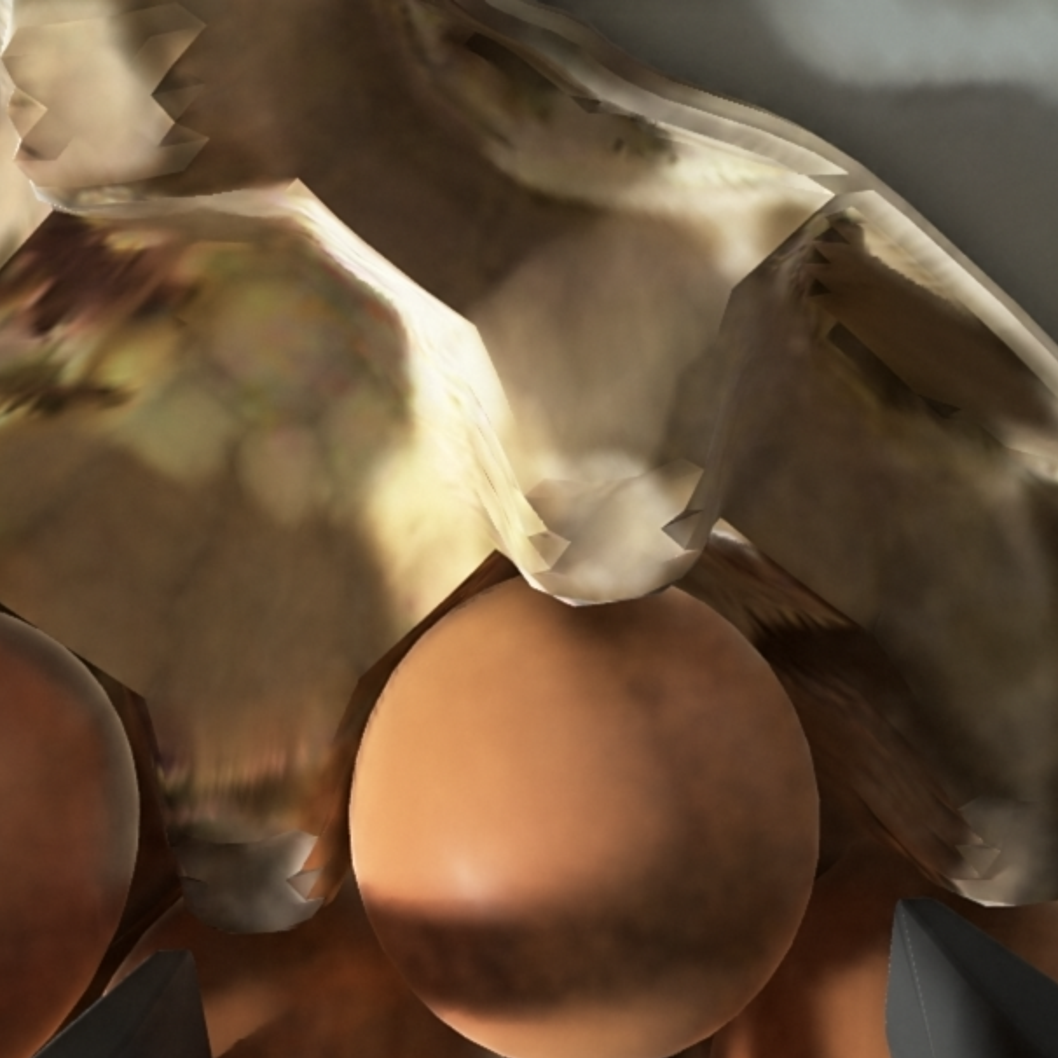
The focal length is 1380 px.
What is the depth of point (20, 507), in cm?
12.8
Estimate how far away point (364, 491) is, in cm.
13.9
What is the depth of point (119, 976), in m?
0.137
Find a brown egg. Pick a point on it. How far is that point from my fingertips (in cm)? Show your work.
Where the fingertips would meet: pixel (542, 985), depth ≈ 11.4 cm
Brown egg: pixel (624, 788), depth ≈ 10.2 cm
Forward = object depth - fingertip depth = 10.2 - 11.4 = -1.2 cm
Right of the fingertips ≈ 0.6 cm
Down from the fingertips ≈ -1.8 cm
Straight-line distance = √(forward² + right² + down²) = √((-1.2)² + 0.6² + (-1.8)²) = 2.2 cm
